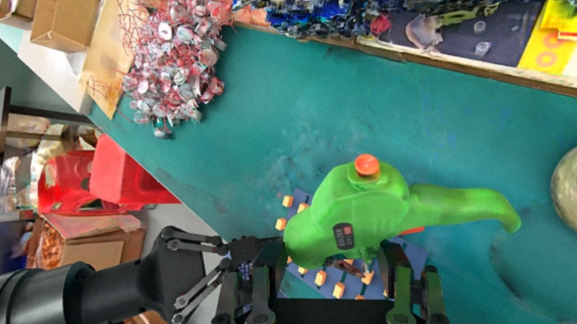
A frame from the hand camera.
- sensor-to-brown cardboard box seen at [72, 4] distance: 664 millimetres
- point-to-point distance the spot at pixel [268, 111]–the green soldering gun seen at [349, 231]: 247 millimetres
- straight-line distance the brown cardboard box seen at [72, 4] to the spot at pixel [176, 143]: 471 millimetres
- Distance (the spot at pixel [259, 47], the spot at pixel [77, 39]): 545 millimetres
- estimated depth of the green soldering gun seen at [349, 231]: 151 millimetres
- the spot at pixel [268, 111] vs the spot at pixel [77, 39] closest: The spot at pixel [268, 111]
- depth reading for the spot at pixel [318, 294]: 299 millimetres
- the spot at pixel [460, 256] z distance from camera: 207 millimetres
